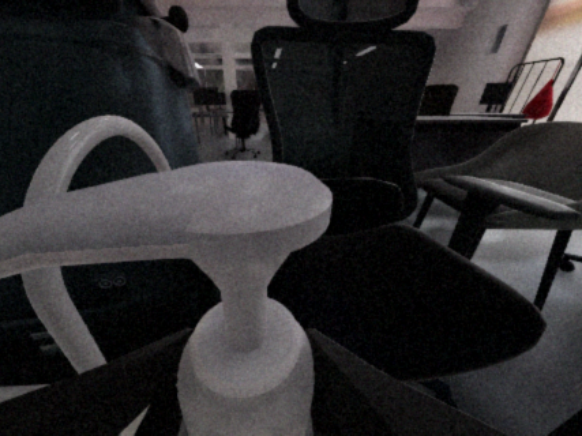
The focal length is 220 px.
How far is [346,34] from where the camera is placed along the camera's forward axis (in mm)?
670

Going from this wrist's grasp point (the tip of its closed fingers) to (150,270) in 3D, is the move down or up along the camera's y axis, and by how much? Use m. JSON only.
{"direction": "down", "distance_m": 0.061}

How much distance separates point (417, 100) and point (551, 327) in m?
1.143

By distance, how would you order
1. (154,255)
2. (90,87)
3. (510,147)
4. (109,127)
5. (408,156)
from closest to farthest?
(154,255), (109,127), (90,87), (408,156), (510,147)

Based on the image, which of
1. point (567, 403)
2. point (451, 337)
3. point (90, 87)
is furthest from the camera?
point (567, 403)

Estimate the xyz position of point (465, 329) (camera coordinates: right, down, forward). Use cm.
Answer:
(31.1, 20.4, 44.1)

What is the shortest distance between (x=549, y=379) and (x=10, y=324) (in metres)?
1.531

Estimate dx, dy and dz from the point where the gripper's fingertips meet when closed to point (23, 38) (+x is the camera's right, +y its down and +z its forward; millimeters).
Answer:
(-310, -258, 161)

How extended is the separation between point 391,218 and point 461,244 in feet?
0.641

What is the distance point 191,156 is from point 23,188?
259 mm

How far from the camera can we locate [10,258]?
21mm

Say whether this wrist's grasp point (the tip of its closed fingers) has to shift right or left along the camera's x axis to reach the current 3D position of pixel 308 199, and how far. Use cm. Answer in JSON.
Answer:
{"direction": "right", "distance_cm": 1.6}

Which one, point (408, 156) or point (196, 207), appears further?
point (408, 156)

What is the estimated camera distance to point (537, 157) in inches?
37.72

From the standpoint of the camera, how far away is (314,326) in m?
0.392

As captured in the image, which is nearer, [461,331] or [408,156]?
[461,331]

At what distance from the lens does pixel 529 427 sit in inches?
28.71

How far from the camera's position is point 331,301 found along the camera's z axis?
0.457 m

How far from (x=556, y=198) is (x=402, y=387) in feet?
3.891

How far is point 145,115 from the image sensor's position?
320 millimetres

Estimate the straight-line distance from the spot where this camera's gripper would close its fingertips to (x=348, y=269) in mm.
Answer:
534

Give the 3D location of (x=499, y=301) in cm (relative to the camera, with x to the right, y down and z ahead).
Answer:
(39.6, 16.3, 47.5)

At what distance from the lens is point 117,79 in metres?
0.284

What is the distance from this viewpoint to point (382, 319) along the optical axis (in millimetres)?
447

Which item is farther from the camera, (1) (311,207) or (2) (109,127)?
(2) (109,127)

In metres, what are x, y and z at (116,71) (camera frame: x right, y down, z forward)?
(-0.246, -0.203, 0.281)

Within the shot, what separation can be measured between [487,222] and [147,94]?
89.1 cm
